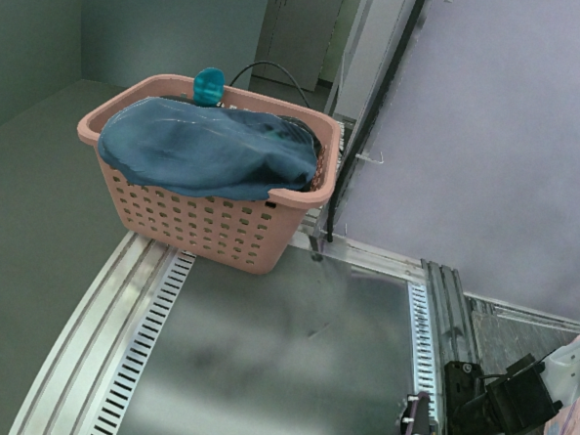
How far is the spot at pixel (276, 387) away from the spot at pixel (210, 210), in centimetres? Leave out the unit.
22.7
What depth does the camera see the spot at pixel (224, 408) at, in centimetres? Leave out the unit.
29.8
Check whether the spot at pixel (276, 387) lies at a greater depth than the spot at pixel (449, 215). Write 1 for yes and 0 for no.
0
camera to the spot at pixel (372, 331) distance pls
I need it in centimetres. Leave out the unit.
42.1
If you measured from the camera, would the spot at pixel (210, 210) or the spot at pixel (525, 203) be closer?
spot at pixel (210, 210)
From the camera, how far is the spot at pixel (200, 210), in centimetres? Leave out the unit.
36.7
